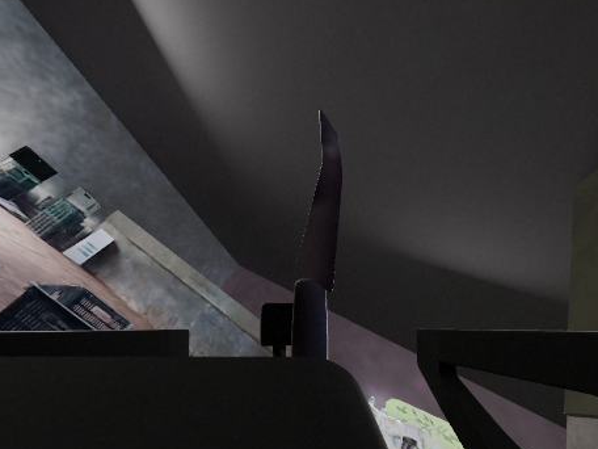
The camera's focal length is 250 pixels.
Prompt: In three-dimensional space, how far apart are the knife at <327, 200> and the spot at pixel <586, 386>, in cm? Just the number.
Response: 13

Prompt: In three-dimensional space, how far apart are the spot at pixel <272, 306> and the spot at pixel <478, 336>, in cm? Just the number.
Response: 22

Prompt: In three-dimensional space, how far apart are the spot at pixel <308, 398> and the spot at pixel <513, 447>, in cm? Just the number.
Response: 8

Prompt: In three-dimensional space, how far apart are the spot at pixel <460, 334> and the spot at pixel <311, 335>, in cm? Just the number.
Response: 8

Prompt: In terms of depth, which comes first from the camera: the spot at pixel <586, 386> or the knife at <327, 200>?
Response: spot at pixel <586, 386>

Prompt: Estimate depth: the spot at pixel <311, 335>. (Unit: cm) Just the number.
Response: 14

Prompt: Who's farther from the camera here, the spot at pixel <478, 336> or the spot at pixel <272, 306>?
Response: spot at pixel <272, 306>

Prompt: How far does the camera sit from the spot at pixel <513, 447>, in cm? Just the number.
Response: 7

